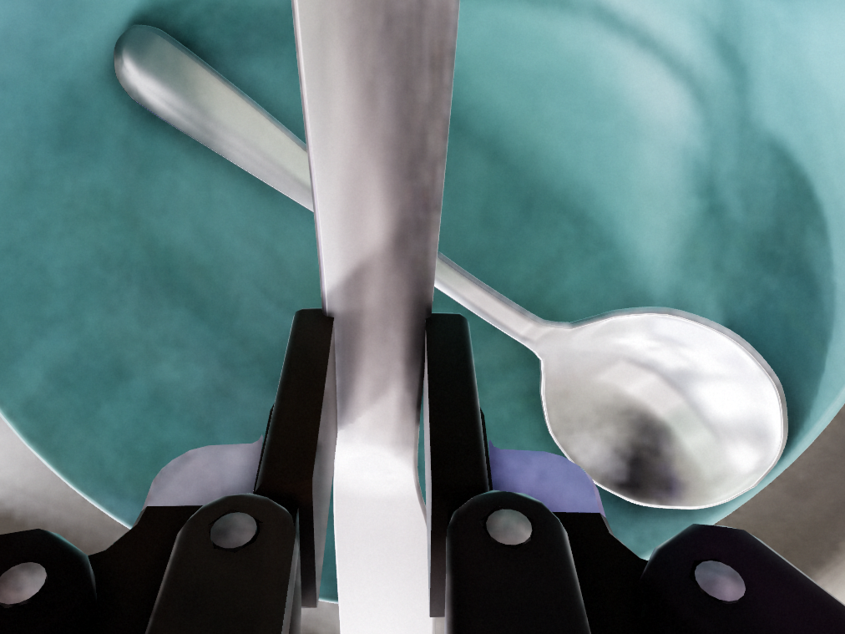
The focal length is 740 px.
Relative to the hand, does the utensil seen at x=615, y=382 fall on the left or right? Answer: right
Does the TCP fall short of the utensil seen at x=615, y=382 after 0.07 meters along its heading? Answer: No
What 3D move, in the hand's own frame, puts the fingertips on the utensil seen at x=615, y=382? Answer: Right: 0.049 meters; down: 0.027 meters; forward: 0.030 meters
